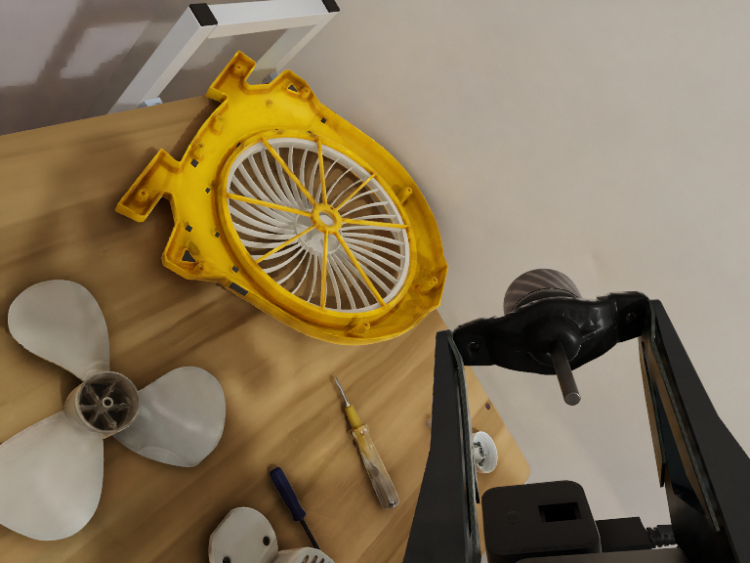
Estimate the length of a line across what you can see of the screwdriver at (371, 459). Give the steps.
Real size ≈ 11.5 cm
Edges: (335, 377), (393, 508)
Size in pixels = √((393 - 335)² + (508 - 377)²) = 143 px
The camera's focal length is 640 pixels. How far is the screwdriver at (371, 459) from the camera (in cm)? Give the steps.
Depth = focal length × real size / size in pixels = 640 × 11.5 / 143 = 51.5 cm
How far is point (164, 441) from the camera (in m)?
0.41
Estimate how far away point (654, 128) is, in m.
0.50
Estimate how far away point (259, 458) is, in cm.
46.0
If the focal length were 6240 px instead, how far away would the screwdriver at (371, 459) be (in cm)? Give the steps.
Depth = focal length × real size / size in pixels = 6240 × 11.5 / 143 = 501.8 cm
